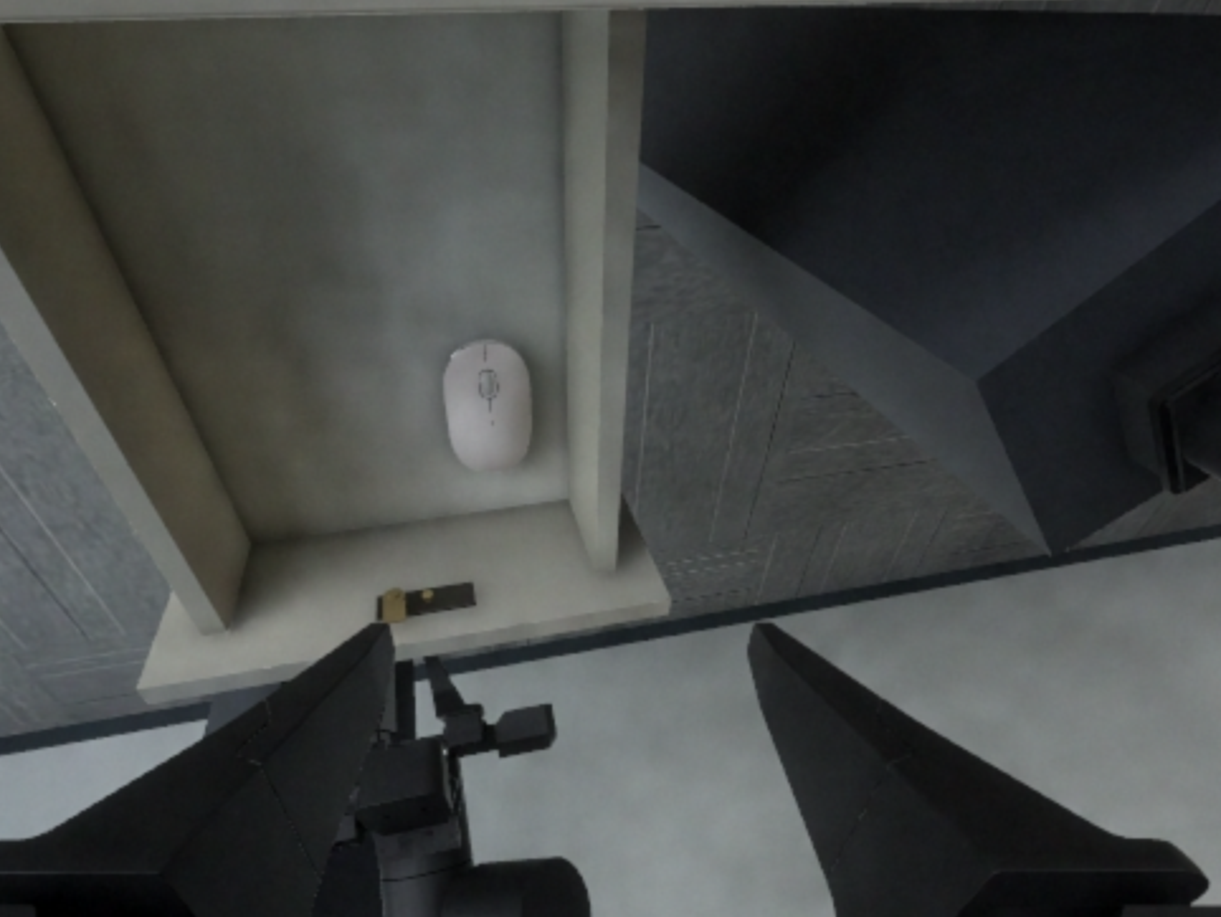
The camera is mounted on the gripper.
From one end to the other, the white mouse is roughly 90 millimeters.
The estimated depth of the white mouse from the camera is 400 millimeters.
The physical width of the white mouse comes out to 57 millimeters.
